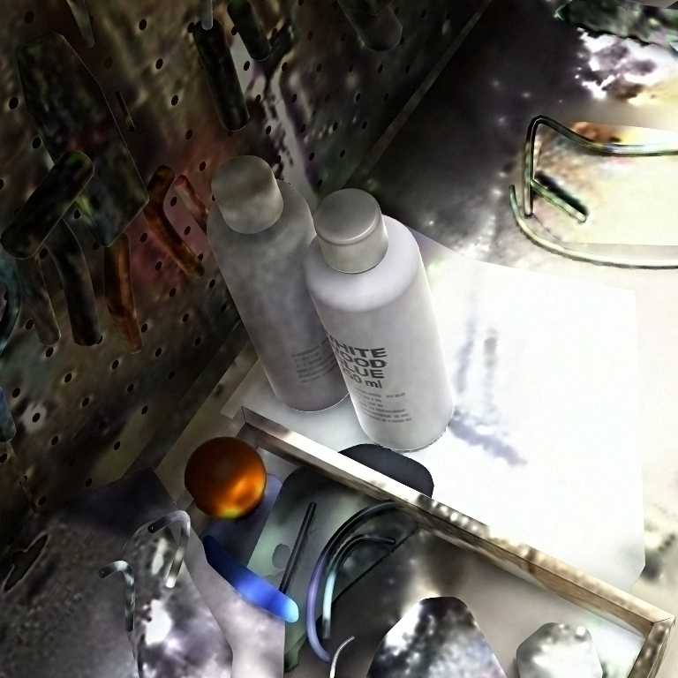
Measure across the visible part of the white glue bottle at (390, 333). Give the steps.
Actual size ≈ 5.1 cm
Opposite edges: (333, 351), (437, 320)
Apparent size = sqrt((437 - 333)^2 + (351 - 320)^2) = 109 px
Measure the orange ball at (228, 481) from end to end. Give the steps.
Actual size ≈ 4.2 cm
Opposite edges: (205, 441), (247, 513)
Apparent size = sqrt((247 - 205)^2 + (513 - 441)^2) = 83 px
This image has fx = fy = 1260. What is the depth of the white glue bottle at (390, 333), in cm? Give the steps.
Depth = focal length * actual size / apparent size = 1260 * 5.1 / 109 = 59.0 cm
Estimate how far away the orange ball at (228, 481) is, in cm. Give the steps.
Depth = focal length * actual size / apparent size = 1260 * 4.2 / 83 = 63.8 cm
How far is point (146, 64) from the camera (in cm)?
58.4
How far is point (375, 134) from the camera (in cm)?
80.3
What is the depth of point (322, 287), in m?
0.54
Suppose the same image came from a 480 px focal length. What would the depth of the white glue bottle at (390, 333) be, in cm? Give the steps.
Depth = focal length * actual size / apparent size = 480 * 5.1 / 109 = 22.5 cm
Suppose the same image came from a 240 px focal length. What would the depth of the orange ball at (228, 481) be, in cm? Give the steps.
Depth = focal length * actual size / apparent size = 240 * 4.2 / 83 = 12.1 cm
